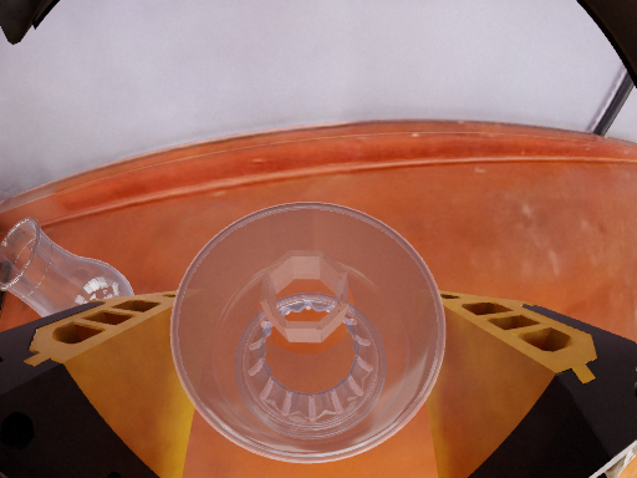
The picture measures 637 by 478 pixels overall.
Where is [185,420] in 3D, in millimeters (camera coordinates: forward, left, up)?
(67, 38, -52)

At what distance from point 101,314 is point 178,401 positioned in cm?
3.1

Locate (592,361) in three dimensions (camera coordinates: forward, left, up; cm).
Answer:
(2.8, -4.3, -1.9)

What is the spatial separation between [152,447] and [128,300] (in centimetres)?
3.9

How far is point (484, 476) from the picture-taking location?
0.038 metres

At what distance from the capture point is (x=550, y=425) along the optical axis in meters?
0.027

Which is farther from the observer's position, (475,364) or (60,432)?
(475,364)

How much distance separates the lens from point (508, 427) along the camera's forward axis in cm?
3.7

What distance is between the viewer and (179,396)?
6.6cm

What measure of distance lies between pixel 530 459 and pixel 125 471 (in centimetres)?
7.4

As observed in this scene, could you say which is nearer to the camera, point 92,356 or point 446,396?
point 92,356

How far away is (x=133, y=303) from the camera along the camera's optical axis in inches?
2.70

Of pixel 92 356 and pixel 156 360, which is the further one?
pixel 156 360

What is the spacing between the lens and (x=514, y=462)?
0.032m

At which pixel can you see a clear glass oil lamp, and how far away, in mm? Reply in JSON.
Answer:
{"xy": [239, 315], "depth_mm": 61}

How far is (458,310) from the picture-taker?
0.063 metres

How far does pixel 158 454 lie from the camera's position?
1.96 inches
